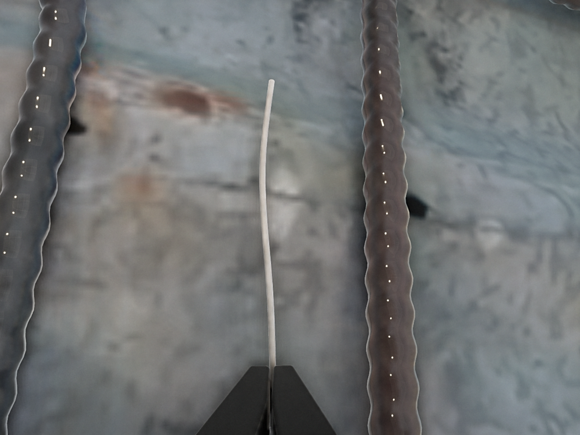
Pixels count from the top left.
### Report the depth value at the brown rebar seen at <390, 312>.
12.1 centimeters

### For this image, determine the depth of the spot at pixel <62, 121>.
12.2 centimeters

### Report the depth value at the spot at pixel <20, 124>.
11.6 centimeters

### Along the viewing direction, how far away is the spot at pixel <63, 76>?
12.4 centimeters

